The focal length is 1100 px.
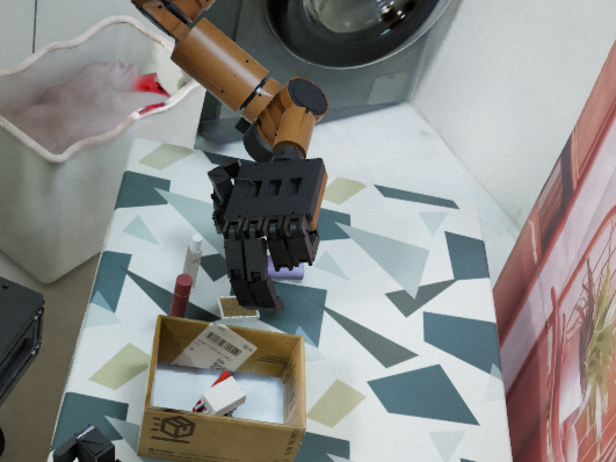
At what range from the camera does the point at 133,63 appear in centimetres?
229.1

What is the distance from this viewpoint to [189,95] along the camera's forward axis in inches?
87.00

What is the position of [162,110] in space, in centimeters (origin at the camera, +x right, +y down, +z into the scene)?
(-28.6, -23.7, 215.8)

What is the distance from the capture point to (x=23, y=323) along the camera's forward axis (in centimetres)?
162.5

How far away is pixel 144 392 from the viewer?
147.0 centimetres

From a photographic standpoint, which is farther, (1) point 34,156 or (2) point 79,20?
(2) point 79,20

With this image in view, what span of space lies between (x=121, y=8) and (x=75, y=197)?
50.2 centimetres

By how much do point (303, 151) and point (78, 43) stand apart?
820 mm

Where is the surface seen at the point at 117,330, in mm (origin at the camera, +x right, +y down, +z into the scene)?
(-267, 139, 1537)

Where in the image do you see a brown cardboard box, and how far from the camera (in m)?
(274, 355), 1.482 m

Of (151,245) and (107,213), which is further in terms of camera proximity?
(107,213)

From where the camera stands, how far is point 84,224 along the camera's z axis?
216.8 centimetres

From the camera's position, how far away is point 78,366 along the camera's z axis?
147.8cm

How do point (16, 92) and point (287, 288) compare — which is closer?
point (287, 288)

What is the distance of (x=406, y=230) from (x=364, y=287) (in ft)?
0.53

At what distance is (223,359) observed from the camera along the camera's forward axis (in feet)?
4.86

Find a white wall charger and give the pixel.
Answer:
(230, 392)

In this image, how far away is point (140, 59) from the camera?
2.35 m

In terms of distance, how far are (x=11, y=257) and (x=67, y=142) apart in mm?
309
